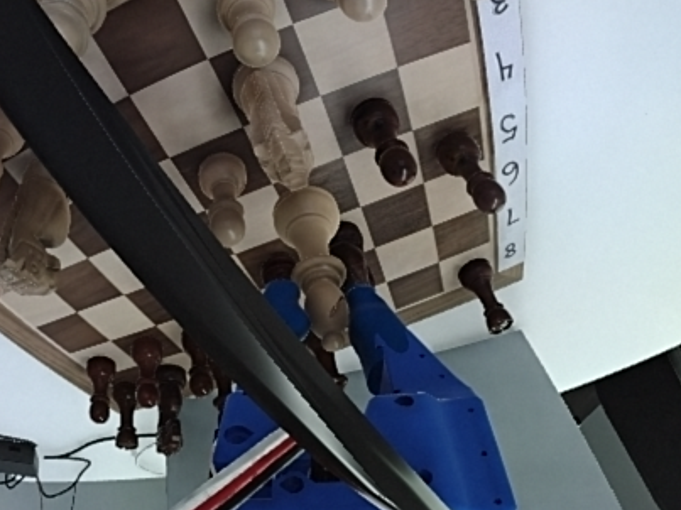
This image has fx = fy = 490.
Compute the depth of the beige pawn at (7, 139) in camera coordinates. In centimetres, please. Approximately 17.5 cm
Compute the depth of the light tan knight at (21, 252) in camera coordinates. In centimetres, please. Approximately 16.8 cm
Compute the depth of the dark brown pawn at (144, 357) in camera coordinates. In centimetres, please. Approximately 31.9 cm
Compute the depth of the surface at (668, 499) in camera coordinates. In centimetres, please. Approximately 80.4 cm
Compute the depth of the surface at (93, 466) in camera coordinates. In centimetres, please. Approximately 53.6 cm
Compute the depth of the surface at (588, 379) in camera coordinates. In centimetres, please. Approximately 70.9 cm
